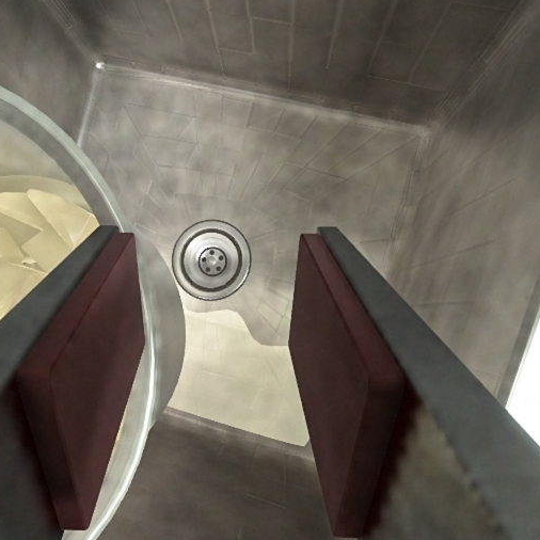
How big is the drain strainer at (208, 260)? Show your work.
Actual size: about 8.2 cm
Opposite edges: (183, 260), (239, 260)
Size in pixels = 239 - 183 = 56 px
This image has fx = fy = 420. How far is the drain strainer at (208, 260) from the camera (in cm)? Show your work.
Distance from the camera = focal length * actual size / size in pixels = 420 * 8.2 / 56 = 61.5 cm
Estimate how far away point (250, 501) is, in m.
0.458
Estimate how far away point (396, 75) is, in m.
0.478
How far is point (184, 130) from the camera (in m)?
0.615
